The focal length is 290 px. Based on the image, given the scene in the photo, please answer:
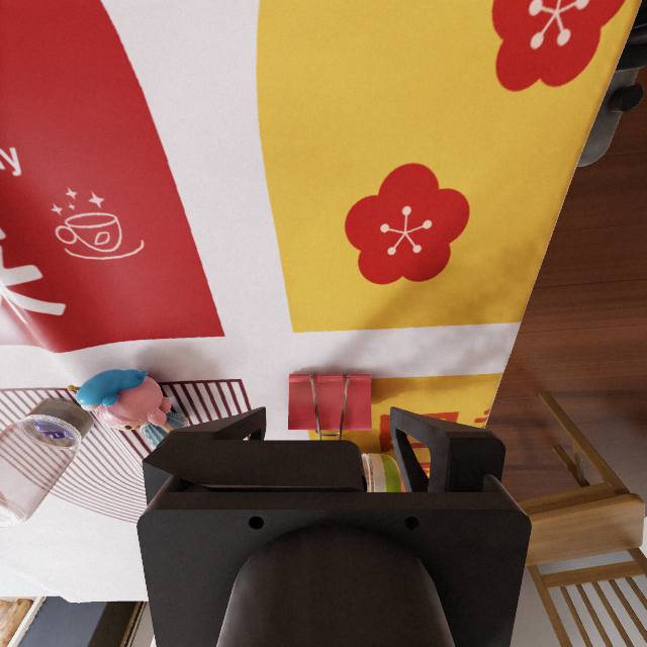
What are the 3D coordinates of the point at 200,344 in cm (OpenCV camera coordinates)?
(-7.2, 1.2, 17.1)

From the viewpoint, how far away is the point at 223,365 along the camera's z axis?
181 millimetres

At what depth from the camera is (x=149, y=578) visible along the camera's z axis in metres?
0.08

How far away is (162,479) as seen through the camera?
92mm

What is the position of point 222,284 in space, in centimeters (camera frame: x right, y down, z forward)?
(-5.1, -2.0, 14.9)

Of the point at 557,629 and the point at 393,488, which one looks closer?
the point at 393,488

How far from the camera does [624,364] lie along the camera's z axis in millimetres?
1183

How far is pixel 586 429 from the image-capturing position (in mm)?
1420

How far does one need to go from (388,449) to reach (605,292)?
1207 mm

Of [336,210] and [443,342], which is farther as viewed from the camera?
[443,342]

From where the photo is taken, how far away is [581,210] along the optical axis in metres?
0.85

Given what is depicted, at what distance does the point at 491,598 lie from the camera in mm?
81

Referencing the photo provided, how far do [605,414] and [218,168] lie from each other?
1.90 m

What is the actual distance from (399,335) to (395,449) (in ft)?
0.21

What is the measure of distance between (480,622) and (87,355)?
0.685 ft

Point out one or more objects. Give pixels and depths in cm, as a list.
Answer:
- jar lid (61, 408): 19.0 cm

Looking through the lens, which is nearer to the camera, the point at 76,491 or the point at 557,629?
the point at 76,491

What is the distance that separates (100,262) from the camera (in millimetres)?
142
